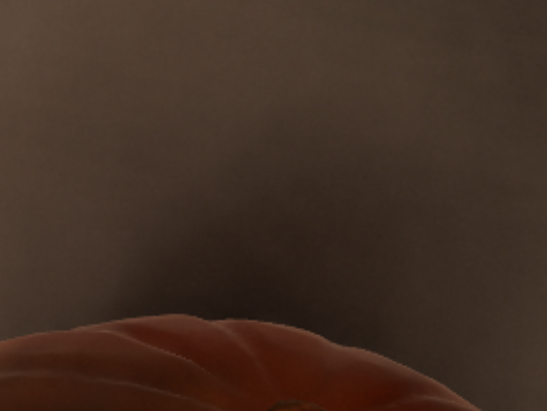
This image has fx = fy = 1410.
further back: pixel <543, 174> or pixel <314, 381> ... pixel <543, 174>
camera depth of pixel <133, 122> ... 12.9 centimetres
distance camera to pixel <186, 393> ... 8.0 centimetres
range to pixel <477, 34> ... 12.8 centimetres
